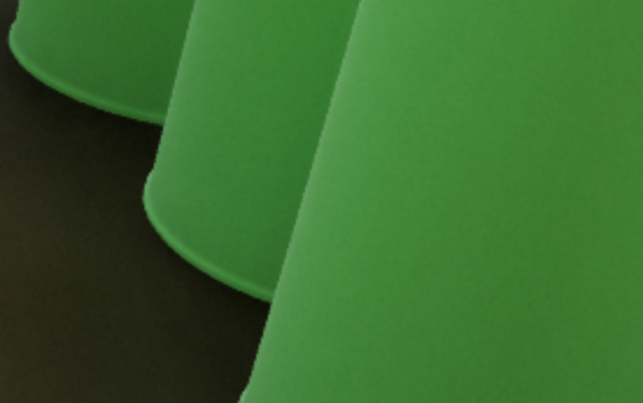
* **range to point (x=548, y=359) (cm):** 15
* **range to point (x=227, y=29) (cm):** 21
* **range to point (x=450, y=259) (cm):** 15
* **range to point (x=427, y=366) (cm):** 15
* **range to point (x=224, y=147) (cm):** 21
